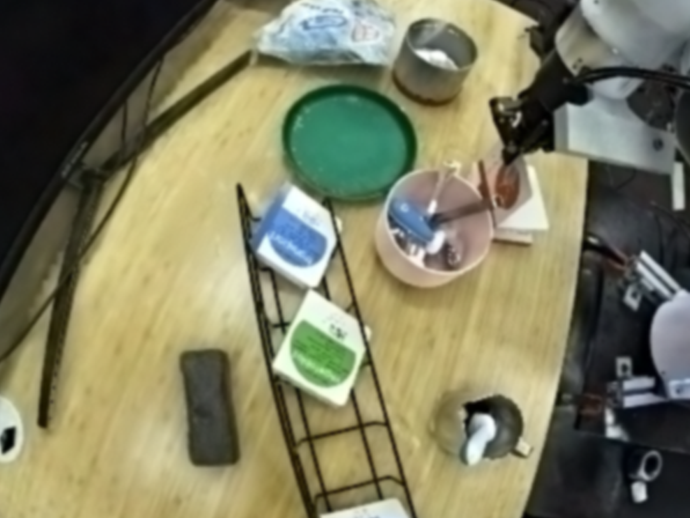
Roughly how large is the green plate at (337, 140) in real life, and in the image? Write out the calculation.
Actual span ≈ 18.7 cm
Edge pixels: (282, 141), (416, 141)
Apparent span = 416 − 282 = 134 px
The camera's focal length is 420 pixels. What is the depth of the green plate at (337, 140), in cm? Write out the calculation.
Depth = focal length × actual span / apparent span = 420 × 18.7 / 134 = 58.6 cm
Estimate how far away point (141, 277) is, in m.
0.45
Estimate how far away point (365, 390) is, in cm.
45.6
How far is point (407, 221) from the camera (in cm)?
46.5
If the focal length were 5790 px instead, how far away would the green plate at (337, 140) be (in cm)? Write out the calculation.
Depth = focal length × actual span / apparent span = 5790 × 18.7 / 134 = 808.0 cm
